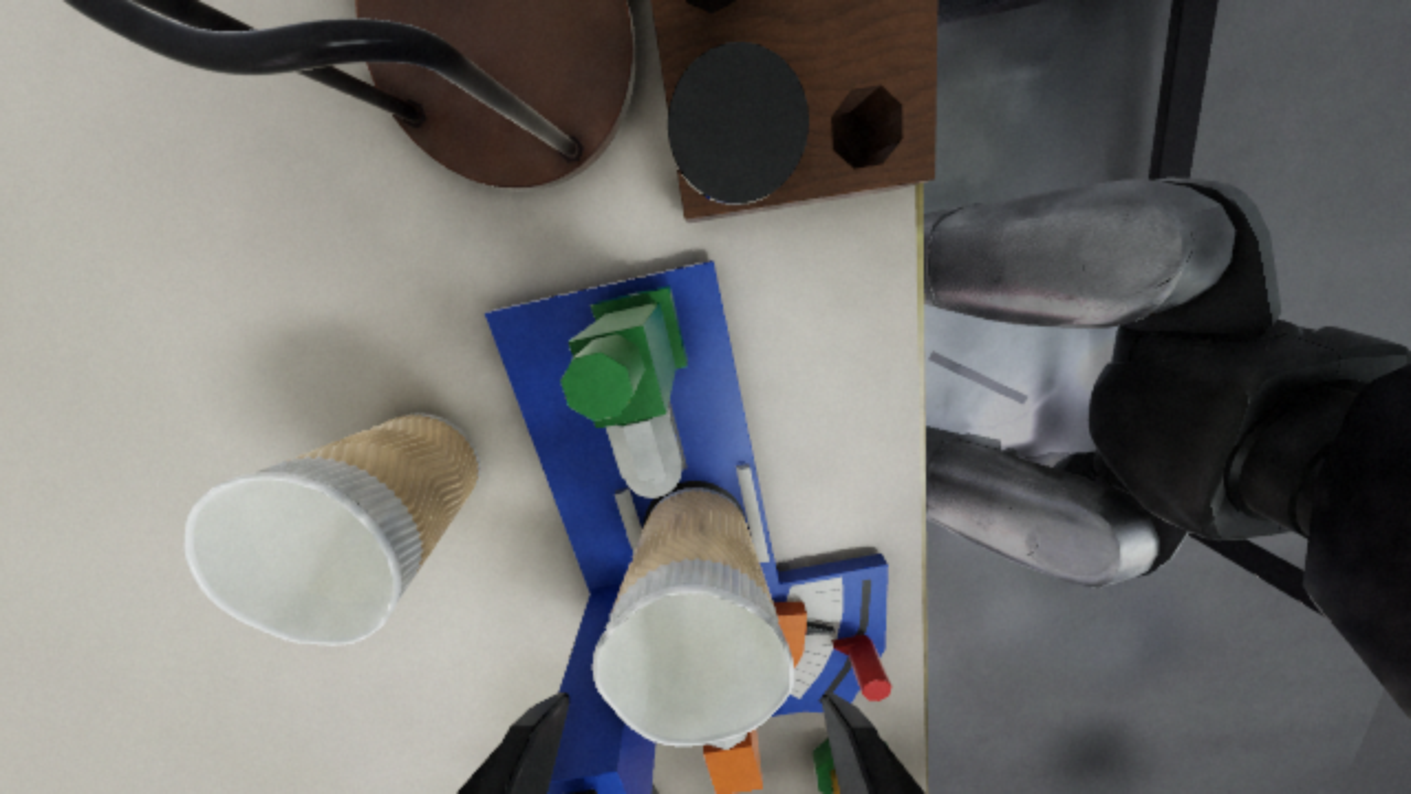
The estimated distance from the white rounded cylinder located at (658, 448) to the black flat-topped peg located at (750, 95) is 10.8 cm.
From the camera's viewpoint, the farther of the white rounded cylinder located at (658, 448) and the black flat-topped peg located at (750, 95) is the white rounded cylinder.
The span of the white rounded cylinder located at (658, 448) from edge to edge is 2.2 cm.
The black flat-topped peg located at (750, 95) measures 4.0 cm across.
